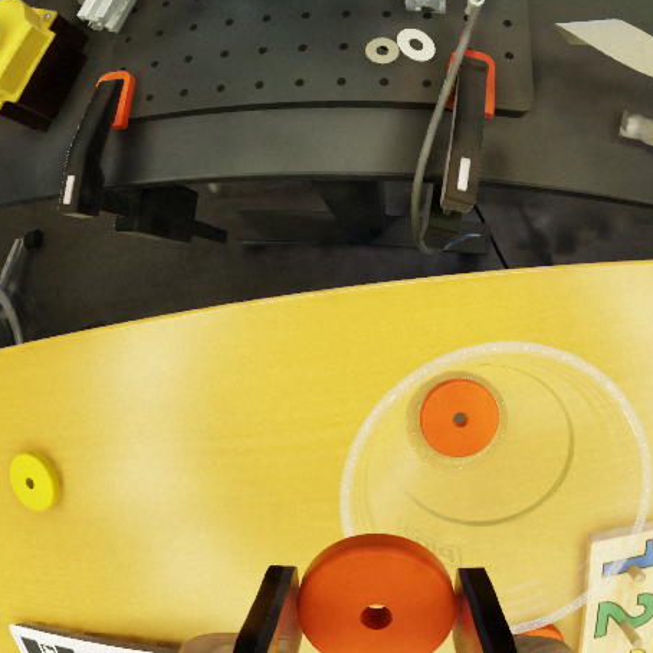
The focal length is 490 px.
Input: Which is more close to camera, the yellow circle seen at (x=33, y=469) or the orange circle seen at (x=404, y=583)?
Output: the orange circle
Input: How far does the camera sit from point (x=171, y=558)? Roughly is fine.
Output: 26 cm
Input: Estimate the distance from the camera to point (x=215, y=281). Roughly is fine.
Output: 128 cm
Input: What depth does the camera see point (x=36, y=154) at? Roughly is fine.
Output: 31 cm
Input: From the camera, how far is point (x=255, y=396)? Roughly is fine.
Output: 24 cm
